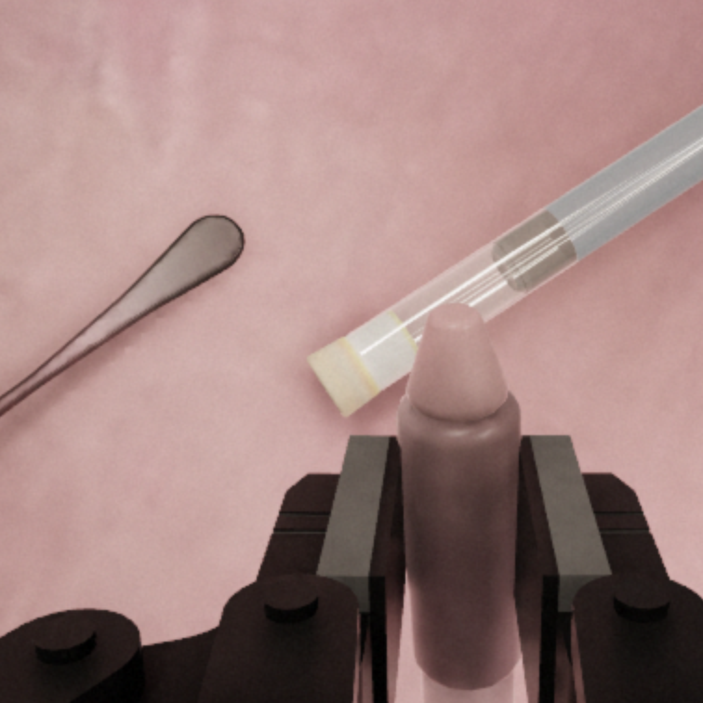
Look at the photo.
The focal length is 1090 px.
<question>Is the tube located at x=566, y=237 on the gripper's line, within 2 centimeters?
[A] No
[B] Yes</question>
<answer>A</answer>
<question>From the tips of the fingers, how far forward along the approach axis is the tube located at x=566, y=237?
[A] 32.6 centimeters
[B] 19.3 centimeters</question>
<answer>B</answer>
